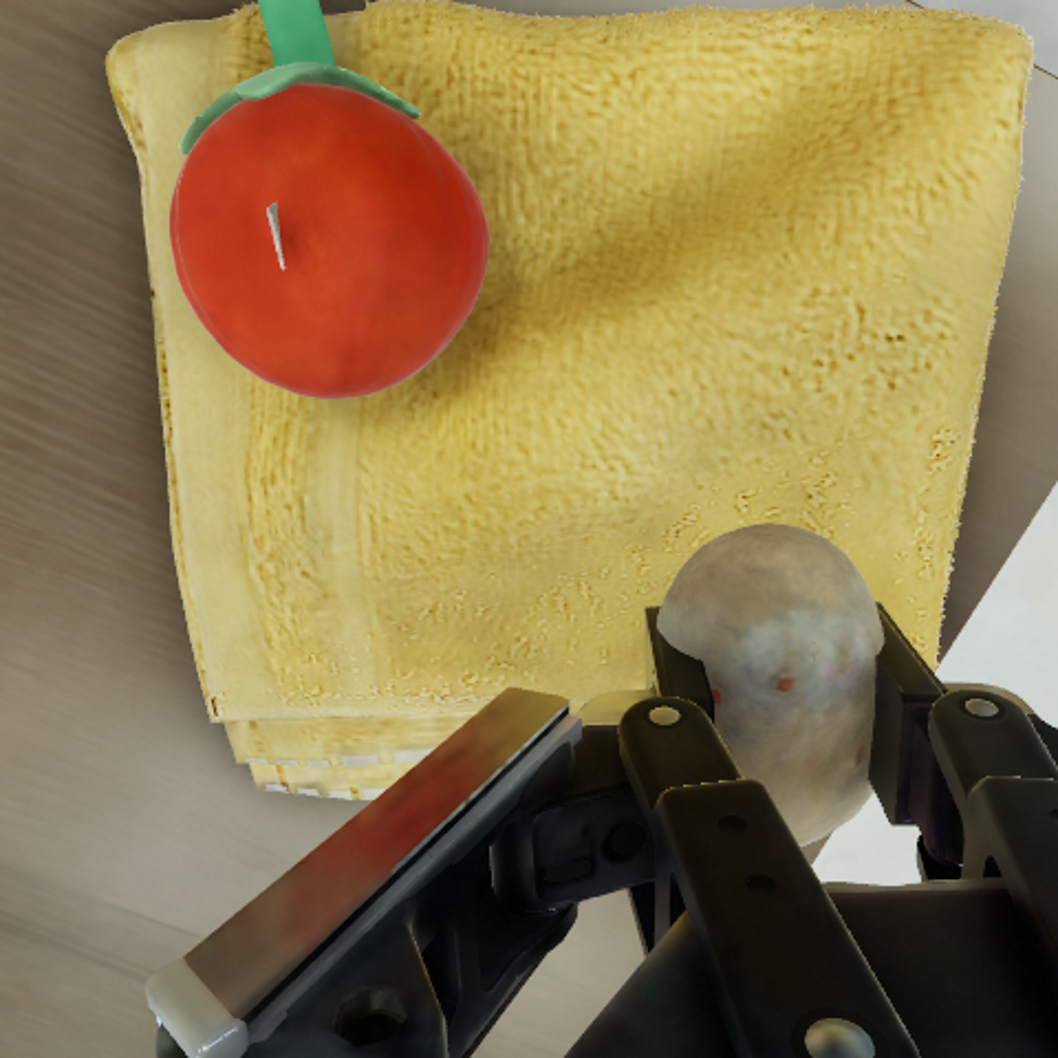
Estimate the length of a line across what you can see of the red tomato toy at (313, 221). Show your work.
Physical size ≈ 5.5 cm
Edges: (207, 106), (436, 355)
Apparent size = sqrt((436 - 207)^2 + (355 - 106)^2) = 338 px
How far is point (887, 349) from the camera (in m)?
0.177
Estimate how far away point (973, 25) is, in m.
0.169
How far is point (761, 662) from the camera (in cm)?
13.9
